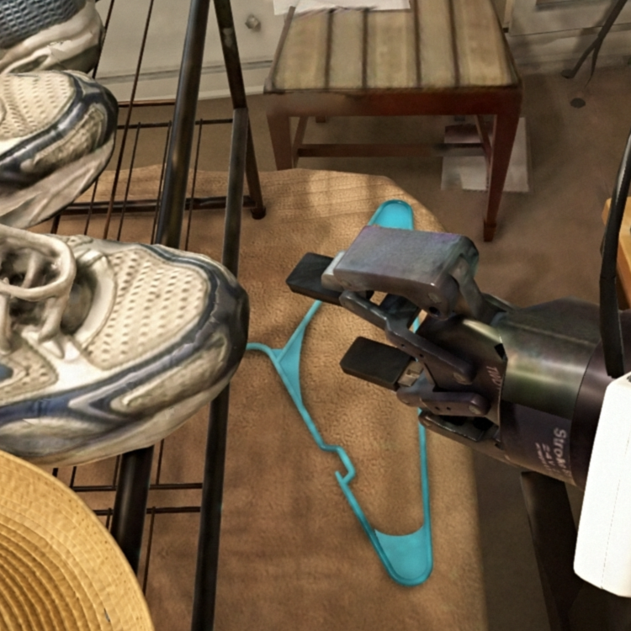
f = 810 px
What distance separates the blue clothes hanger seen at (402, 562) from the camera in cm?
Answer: 63.8
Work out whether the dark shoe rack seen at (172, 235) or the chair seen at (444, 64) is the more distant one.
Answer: chair
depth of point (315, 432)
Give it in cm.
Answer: 71.0
